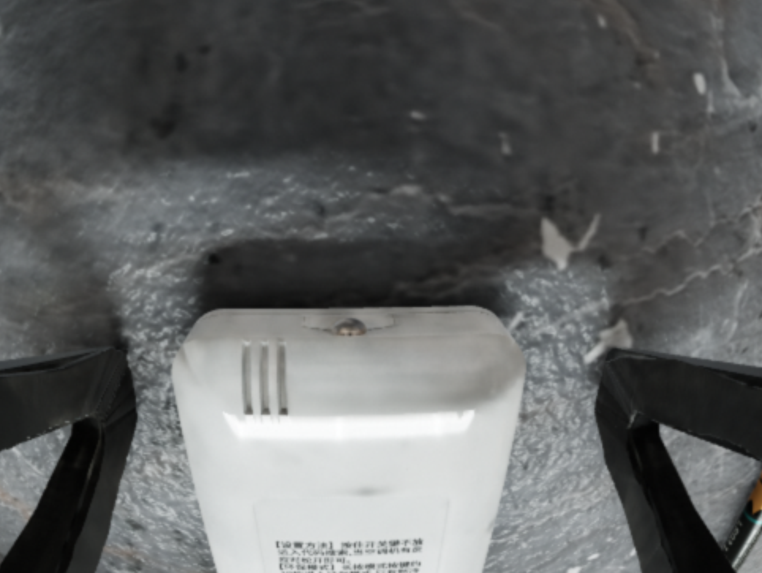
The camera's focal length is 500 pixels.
Compared with the fingertips, the surface at x=691, y=5 sits off to the side by 59 mm to the right.
The lateral and vertical move bringing the gripper in line with the surface at x=664, y=280 is 58 mm to the right and 18 mm up.
Looking down the gripper's axis, the fingertips are behind the surface at x=664, y=280 by 7 mm.
Looking through the wrist camera, the vertical separation between the gripper's forward line and the surface at x=691, y=5 is 71 mm up.
